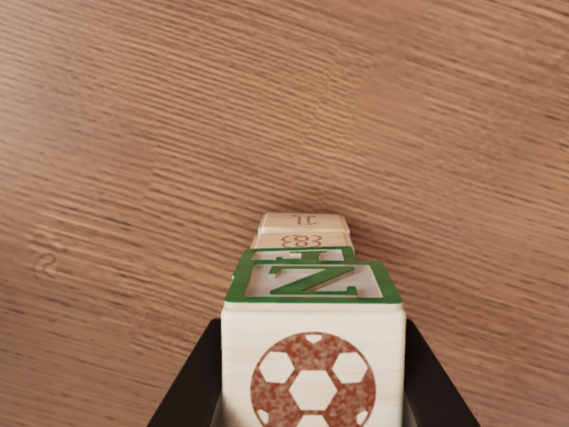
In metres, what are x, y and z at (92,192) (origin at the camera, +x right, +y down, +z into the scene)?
(-0.070, -0.008, 0.225)

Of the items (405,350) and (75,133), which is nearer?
(405,350)

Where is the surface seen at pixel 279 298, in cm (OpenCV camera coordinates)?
(-0.1, 1.4, 9.9)

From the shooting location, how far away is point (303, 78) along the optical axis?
216mm

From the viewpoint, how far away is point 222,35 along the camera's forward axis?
0.705 ft

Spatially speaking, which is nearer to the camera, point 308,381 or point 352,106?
point 308,381

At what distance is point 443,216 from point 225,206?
0.262 feet

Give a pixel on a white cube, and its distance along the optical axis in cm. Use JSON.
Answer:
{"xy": [309, 357], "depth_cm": 9.8}

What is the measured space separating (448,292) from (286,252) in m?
0.09

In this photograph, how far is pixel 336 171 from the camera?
0.22 meters

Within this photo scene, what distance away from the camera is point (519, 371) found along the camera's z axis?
23.2 centimetres

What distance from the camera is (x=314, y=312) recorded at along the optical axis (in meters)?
0.10

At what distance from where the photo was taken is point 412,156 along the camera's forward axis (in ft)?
0.72

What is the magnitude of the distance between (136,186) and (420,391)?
15.2 cm

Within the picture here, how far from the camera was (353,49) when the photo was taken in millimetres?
214

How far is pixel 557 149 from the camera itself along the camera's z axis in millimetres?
218

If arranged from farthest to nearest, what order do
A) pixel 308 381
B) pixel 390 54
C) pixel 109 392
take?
pixel 109 392, pixel 390 54, pixel 308 381
